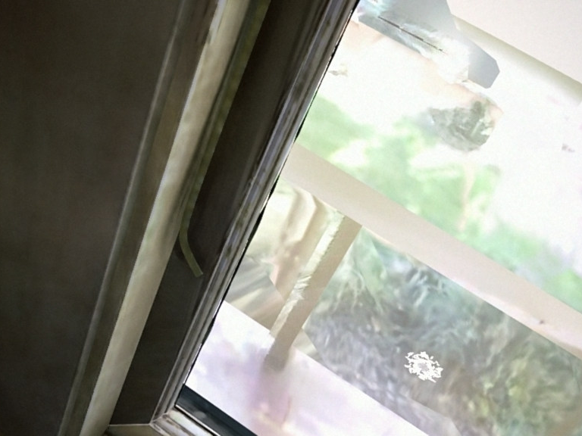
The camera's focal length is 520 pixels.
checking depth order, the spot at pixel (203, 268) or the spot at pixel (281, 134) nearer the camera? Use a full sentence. From the camera's viewpoint, the closer of the spot at pixel (203, 268) and the spot at pixel (281, 134) is the spot at pixel (281, 134).
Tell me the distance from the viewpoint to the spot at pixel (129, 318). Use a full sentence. The photo places the spot at pixel (129, 318) at a depth of 37.4 centimetres.
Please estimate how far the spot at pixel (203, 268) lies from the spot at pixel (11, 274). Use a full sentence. The actual distance between the spot at pixel (203, 268) and the spot at pixel (11, 274) is close to 13.3 centimetres.
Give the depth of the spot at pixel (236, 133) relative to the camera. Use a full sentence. The camera is separated from the spot at pixel (236, 133) by 32.1 centimetres.
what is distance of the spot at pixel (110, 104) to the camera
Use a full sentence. Relative to the camera, the spot at pixel (110, 104) sits at a depth of 28.0 centimetres.
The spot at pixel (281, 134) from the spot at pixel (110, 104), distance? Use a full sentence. From the spot at pixel (281, 134) to the spot at pixel (110, 104) it is 9.8 centimetres.
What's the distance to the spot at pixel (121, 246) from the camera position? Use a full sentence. From the lens, the spot at pixel (121, 246) is about 32.9 centimetres away.
